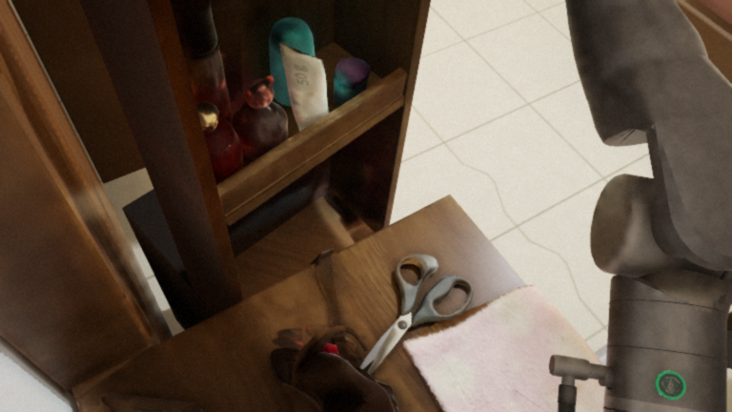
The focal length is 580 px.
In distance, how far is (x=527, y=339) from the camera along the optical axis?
591 mm

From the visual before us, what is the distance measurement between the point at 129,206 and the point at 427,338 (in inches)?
24.35

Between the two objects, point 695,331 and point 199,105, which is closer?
point 695,331

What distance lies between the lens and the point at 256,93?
562mm

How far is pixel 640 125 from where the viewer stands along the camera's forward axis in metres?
0.300

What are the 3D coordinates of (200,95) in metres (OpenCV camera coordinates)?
(-0.161, -0.107, 0.568)

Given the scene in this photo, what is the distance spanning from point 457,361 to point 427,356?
0.096 feet

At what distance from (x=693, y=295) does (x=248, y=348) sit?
40.1 cm

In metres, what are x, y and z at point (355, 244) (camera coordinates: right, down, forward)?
(-0.011, 0.042, 0.641)

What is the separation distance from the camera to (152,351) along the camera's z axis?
0.558 meters

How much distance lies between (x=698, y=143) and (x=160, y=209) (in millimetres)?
861

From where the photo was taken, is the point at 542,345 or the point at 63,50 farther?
the point at 63,50

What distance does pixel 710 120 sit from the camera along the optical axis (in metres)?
0.289

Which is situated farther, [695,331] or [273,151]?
[273,151]

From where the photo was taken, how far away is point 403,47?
25.52 inches

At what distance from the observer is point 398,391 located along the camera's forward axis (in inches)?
21.82

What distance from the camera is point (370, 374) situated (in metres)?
0.553
